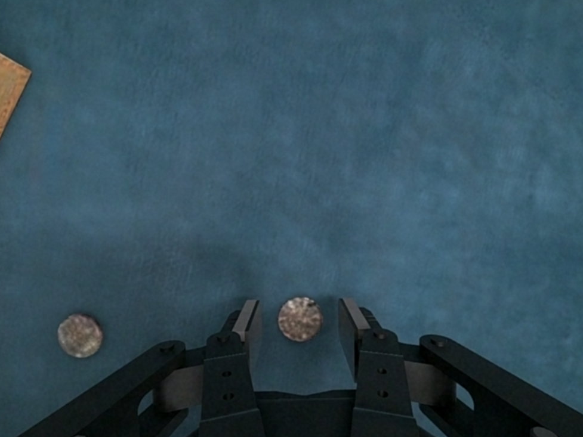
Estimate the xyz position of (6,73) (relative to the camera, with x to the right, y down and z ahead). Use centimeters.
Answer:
(-14.2, -7.2, 14.8)

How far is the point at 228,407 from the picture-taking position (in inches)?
2.58

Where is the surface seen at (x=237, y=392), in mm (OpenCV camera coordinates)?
(-13, 42, 70)

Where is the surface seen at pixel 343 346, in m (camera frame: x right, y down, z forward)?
(0.024, 0.060, 0.139)

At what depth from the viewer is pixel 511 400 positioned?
0.237 feet

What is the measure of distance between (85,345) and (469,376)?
18.7 cm

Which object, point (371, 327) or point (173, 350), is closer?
point (173, 350)

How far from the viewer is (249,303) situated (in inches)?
5.66

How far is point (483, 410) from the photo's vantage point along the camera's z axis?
0.078m

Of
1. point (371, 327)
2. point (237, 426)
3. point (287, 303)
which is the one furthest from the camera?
point (287, 303)

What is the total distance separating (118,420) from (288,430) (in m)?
0.045

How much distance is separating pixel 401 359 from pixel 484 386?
0.070 ft

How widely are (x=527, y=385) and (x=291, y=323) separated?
0.107 m

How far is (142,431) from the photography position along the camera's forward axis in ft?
0.296

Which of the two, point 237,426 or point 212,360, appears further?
point 212,360

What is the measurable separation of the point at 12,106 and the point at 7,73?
1.8cm

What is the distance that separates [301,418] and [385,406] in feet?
0.065

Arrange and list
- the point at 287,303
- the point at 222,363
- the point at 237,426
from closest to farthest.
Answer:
1. the point at 237,426
2. the point at 222,363
3. the point at 287,303

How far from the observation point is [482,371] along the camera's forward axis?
8.4cm

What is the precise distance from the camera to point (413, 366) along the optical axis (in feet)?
0.322

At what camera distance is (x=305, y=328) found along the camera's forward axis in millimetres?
164

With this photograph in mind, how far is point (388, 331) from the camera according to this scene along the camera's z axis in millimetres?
109

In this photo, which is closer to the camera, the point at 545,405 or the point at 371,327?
the point at 545,405
